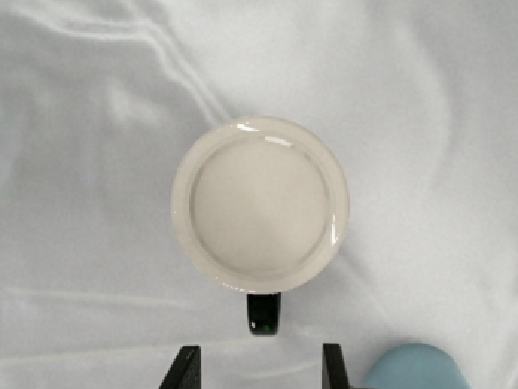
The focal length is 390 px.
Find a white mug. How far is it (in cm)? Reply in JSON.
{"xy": [261, 182], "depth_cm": 19.0}
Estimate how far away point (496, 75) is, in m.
0.28
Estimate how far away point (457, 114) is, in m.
0.28
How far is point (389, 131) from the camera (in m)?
0.28
